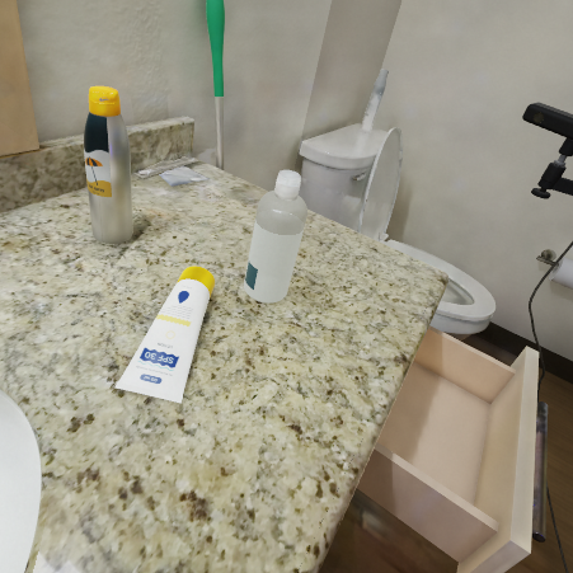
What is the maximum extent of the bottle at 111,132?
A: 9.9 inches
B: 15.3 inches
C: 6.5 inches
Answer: C
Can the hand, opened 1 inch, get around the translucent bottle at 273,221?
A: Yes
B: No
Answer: B
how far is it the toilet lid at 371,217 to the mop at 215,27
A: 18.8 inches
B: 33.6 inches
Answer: B
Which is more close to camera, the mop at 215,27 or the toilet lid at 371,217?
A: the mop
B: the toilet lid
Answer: A
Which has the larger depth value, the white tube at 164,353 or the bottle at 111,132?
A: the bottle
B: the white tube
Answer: A
